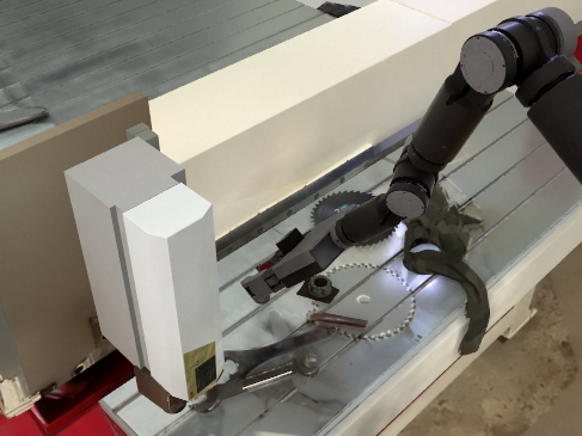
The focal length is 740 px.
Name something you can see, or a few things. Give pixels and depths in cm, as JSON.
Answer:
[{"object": "open-end wrench", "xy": [226, 390], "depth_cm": 123.0}, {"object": "dark olive cloth", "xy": [439, 215], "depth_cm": 152.5}, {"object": "reddish-brown bar", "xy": [359, 325], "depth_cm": 133.6}, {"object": "dark flat wrench", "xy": [250, 358], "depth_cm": 128.6}]

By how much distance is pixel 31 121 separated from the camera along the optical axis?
6.083ft

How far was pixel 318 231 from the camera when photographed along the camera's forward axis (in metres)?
1.203

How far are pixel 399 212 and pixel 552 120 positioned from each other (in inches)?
10.51

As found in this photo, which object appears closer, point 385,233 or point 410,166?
point 410,166

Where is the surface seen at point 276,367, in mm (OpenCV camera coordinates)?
(-24, 256, 1266)

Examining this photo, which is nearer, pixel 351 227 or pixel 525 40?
pixel 525 40

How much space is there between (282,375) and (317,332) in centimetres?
11.7

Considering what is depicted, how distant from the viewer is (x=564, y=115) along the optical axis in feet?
2.773

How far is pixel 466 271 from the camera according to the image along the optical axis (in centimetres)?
145.3

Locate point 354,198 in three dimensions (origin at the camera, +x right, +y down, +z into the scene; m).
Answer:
(0.141, -0.042, 1.634)

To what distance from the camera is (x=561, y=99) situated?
2.777 ft

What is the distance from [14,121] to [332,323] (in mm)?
1005

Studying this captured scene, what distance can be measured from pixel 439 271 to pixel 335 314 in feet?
0.799

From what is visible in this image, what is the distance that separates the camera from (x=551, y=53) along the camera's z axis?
87.0 cm

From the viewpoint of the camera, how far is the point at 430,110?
95.0cm

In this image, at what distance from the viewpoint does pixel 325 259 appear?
1.119 metres
